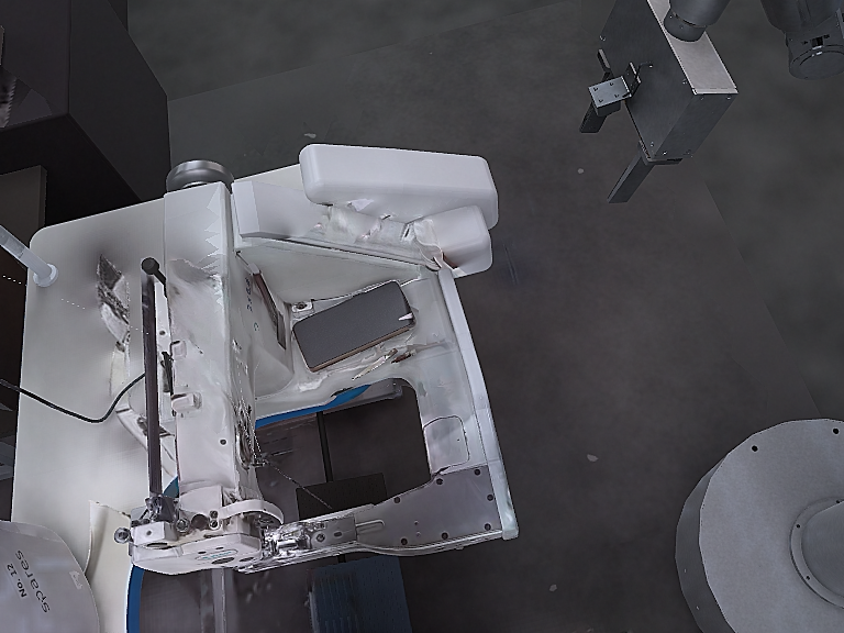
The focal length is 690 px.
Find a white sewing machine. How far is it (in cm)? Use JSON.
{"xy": [364, 234], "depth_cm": 94.7}
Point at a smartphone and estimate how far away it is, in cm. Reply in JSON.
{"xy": [318, 339], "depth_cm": 97.5}
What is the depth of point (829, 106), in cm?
201.9
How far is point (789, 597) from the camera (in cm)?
124.5
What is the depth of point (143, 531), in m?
0.649
